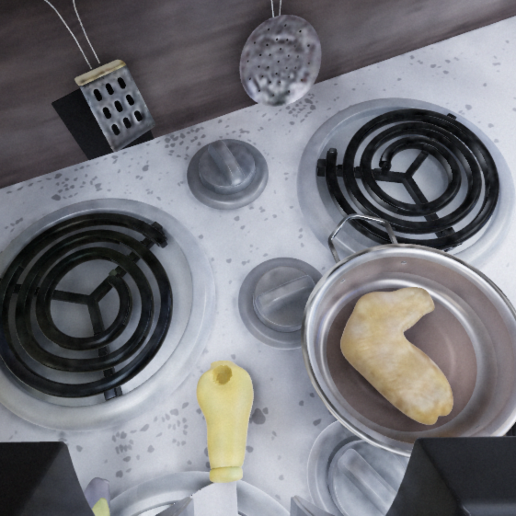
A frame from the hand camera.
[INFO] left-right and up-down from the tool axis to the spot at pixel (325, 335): 0.046 metres to the right, then 0.018 metres up
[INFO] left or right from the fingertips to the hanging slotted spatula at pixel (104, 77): Left
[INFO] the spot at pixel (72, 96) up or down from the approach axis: Up
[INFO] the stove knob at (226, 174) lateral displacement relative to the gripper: 0.009 metres to the left
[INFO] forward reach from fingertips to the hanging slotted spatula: 0.125 metres
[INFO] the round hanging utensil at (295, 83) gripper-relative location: 0.036 metres to the right, then 0.151 metres up, then 0.171 metres forward
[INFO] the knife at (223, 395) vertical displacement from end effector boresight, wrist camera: 0.003 metres up
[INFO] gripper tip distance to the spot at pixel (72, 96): 0.221 metres
